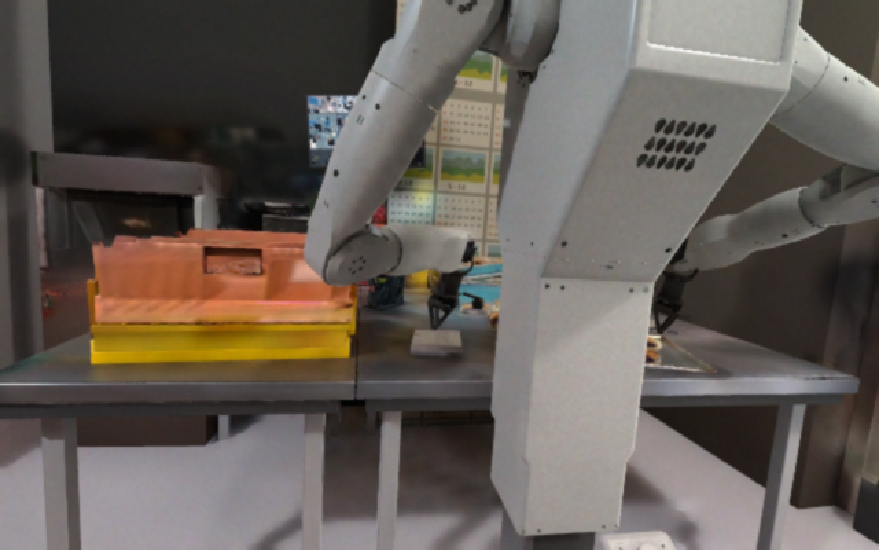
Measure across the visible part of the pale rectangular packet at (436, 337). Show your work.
True size ≈ 12.3 cm
Opposite edges: (413, 336), (459, 339)
Size in the image = √((459 − 413)² + (339 − 336)²) = 46 px
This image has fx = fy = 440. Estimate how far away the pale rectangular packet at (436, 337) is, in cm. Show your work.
Distance = focal length × true size / size in the image = 440 × 12.3 / 46 = 117.7 cm
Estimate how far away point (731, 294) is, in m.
2.013
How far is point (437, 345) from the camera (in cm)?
109.3
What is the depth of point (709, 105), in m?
0.443
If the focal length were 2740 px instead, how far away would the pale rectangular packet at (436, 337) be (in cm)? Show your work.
Distance = focal length × true size / size in the image = 2740 × 12.3 / 46 = 732.7 cm
